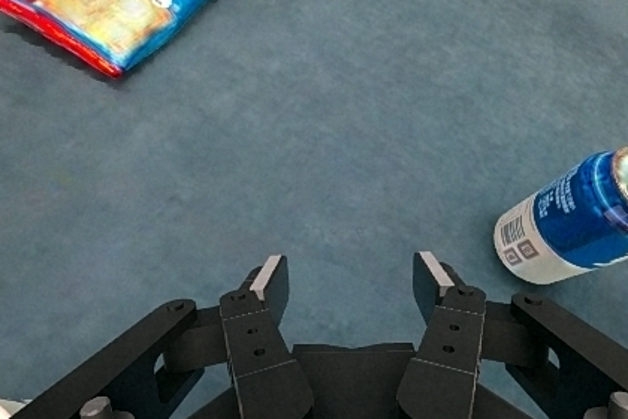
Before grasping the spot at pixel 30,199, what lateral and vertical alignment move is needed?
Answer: Before approaching the spot at pixel 30,199, the arm must first move 22.4 centimetres left and 1.7 centimetres up.
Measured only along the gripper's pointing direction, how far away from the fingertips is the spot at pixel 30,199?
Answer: Only counting the approach direction, the spot at pixel 30,199 is forward of the fingertip plane by 8.6 centimetres.
